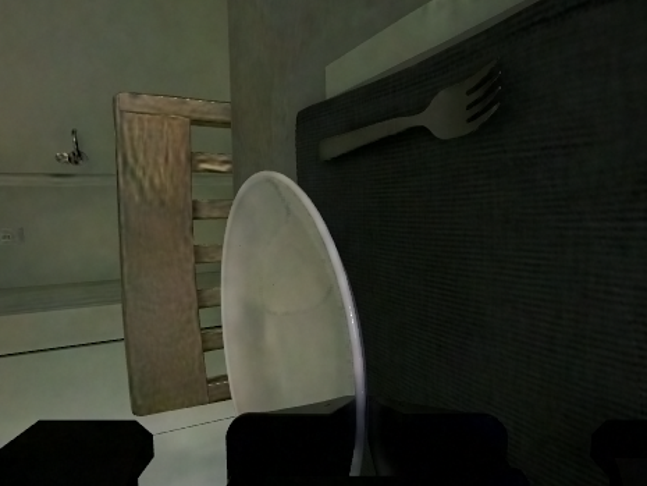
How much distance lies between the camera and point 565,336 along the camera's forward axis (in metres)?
0.182

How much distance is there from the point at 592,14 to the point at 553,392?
0.143 metres

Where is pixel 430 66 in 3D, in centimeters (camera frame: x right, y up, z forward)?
(5.5, 9.1, 24.7)

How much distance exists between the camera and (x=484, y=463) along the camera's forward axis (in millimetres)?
121

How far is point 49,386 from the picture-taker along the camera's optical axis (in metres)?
1.654

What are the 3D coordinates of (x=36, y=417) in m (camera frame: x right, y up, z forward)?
(-0.955, -0.584, 1.647)

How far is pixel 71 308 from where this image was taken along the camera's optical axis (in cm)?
166.3

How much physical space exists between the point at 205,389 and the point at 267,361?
0.380 m

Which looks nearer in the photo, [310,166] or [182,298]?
[310,166]

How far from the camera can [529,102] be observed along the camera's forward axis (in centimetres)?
19.2

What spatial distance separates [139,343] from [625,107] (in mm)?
628

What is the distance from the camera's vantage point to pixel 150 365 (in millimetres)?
650

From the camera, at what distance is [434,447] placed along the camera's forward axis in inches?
5.07

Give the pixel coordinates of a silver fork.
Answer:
(452,110)

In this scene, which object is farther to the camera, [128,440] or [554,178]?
[554,178]

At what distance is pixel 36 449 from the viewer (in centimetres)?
11.5

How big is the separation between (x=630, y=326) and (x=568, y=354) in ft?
0.095

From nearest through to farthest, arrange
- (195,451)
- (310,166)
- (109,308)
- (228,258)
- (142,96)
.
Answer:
(228,258), (310,166), (142,96), (109,308), (195,451)

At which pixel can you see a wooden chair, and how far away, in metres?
(160,350), 0.654 metres
